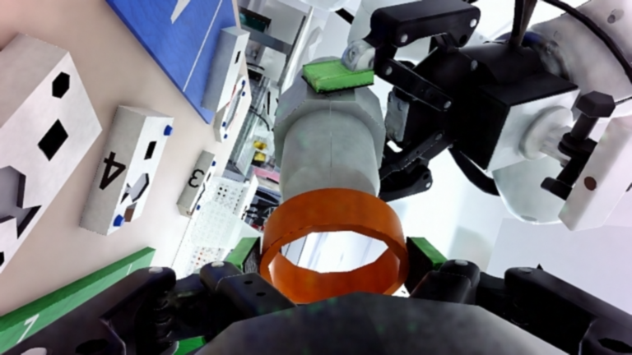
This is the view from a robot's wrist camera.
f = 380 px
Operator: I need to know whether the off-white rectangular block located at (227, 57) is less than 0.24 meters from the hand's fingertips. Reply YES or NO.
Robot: NO
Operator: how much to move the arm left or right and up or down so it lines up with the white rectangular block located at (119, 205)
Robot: left by 0.163 meters, then up by 0.003 meters
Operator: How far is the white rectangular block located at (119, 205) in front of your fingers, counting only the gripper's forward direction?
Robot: 0.122 meters
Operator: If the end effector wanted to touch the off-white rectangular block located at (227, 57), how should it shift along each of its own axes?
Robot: left by 0.114 meters, then up by 0.154 meters, then forward by 0.296 meters
